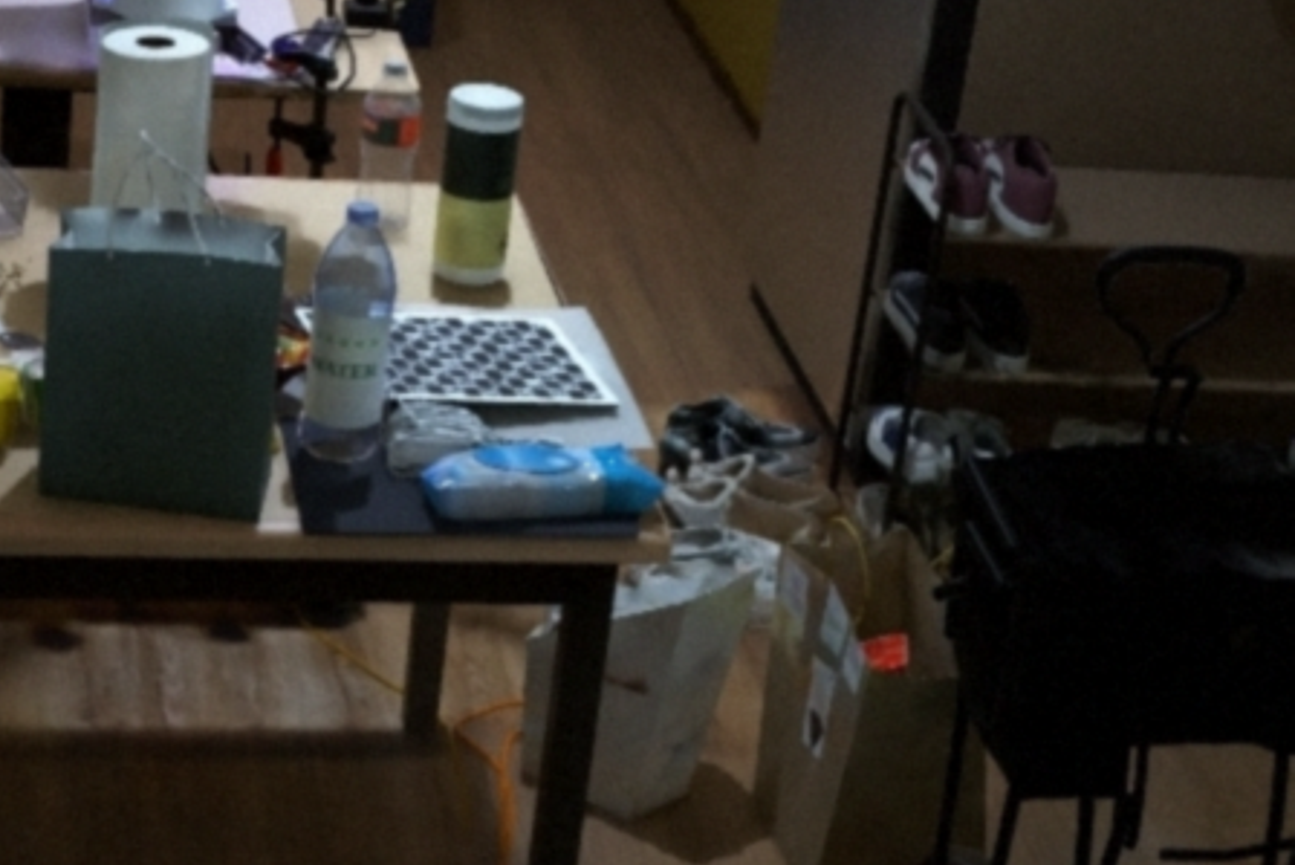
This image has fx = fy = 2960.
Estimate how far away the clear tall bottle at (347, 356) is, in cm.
302.2
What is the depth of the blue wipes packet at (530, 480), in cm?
296.0
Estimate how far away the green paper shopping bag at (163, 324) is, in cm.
270.7
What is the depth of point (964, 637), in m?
3.173
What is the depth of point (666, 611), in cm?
365.4
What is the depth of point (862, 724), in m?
3.531
